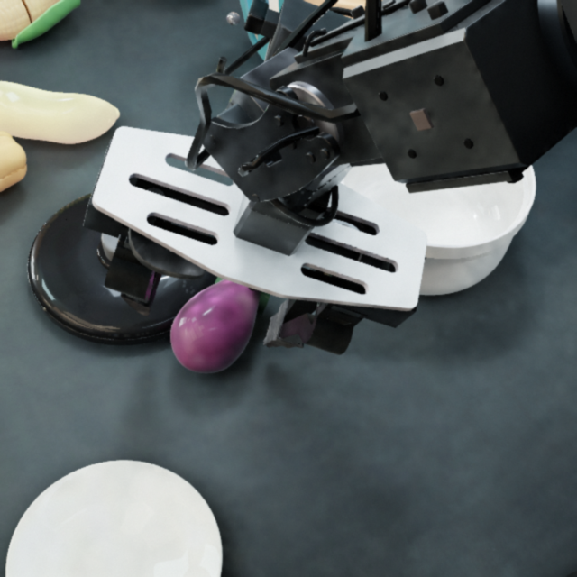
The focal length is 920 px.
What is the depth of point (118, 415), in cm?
48.8
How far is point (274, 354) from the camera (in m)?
0.517
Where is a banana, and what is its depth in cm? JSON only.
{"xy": [67, 111], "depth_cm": 57.6}
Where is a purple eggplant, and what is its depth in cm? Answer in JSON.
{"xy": [218, 338], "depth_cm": 48.0}
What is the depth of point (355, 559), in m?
0.450
